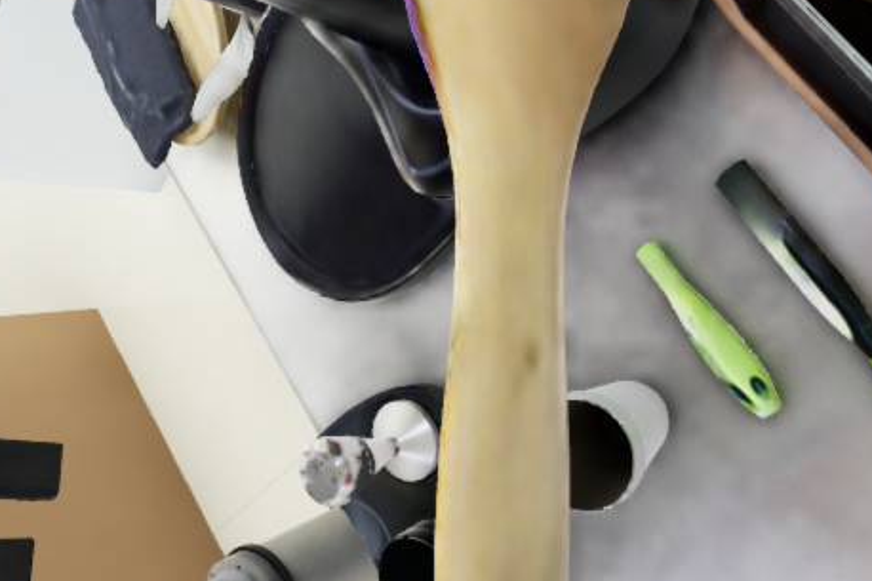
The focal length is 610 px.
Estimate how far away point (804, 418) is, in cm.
29.9
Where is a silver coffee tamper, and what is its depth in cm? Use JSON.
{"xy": [336, 480], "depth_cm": 35.2}
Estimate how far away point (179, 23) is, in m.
0.483
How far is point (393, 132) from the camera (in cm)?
34.5
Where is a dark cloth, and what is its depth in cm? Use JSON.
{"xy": [145, 109], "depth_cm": 48.4}
